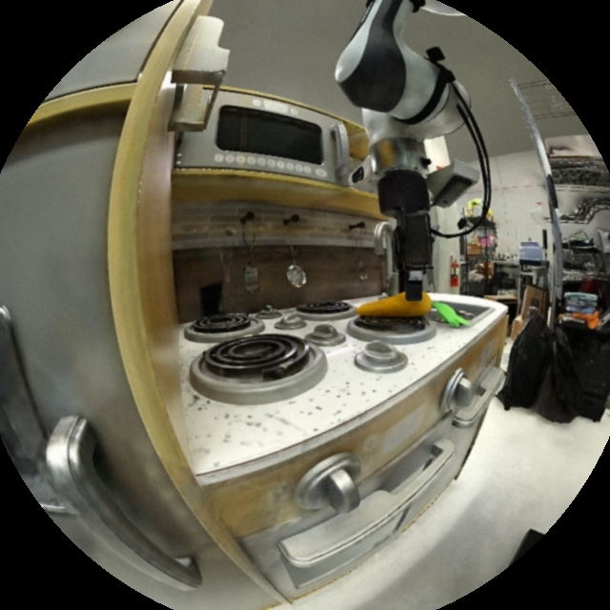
### What depth would a depth sensor at the camera report for the microwave door at 263,149? (Unit: meters)
0.307

### What depth would a depth sensor at the camera report for the hob knob at 374,353? (Unit: meters)
0.205

### What depth would a depth sensor at the camera report for pixel 408,416? (Unit: meters)
0.180

### What depth would a depth sensor at the camera report for the oven knob at 342,498? (Unit: meters)
0.104

### What depth would a depth sensor at the camera report for the yellow-orange toy vegetable at 396,301? (Unit: meters)
0.303

### What depth would a depth sensor at the camera report for the oven door at 319,555? (Unit: meters)
0.107

### I need to know if pixel 298,434 is closer than 0.2 m to the camera.
yes

